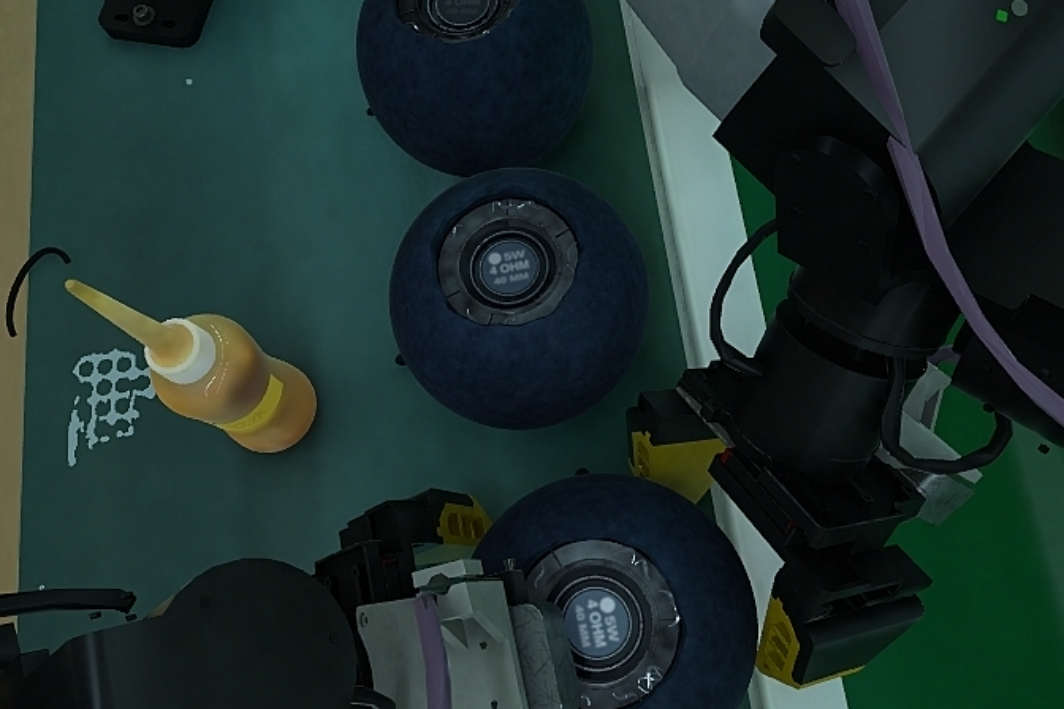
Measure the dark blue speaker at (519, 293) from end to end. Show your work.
True size ≈ 12.2 cm
Edge pixels: (519, 167), (519, 430)
Size in the image = 430 - 167 = 263 px
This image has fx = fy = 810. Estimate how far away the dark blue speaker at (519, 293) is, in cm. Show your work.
Distance from the camera = focal length × true size / size in the image = 810 × 12.2 / 263 = 37.6 cm
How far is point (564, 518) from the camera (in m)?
0.324
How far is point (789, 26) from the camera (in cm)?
18.7
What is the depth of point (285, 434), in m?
0.449
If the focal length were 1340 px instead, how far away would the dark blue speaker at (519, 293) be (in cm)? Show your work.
Distance from the camera = focal length × true size / size in the image = 1340 × 12.2 / 263 = 62.2 cm
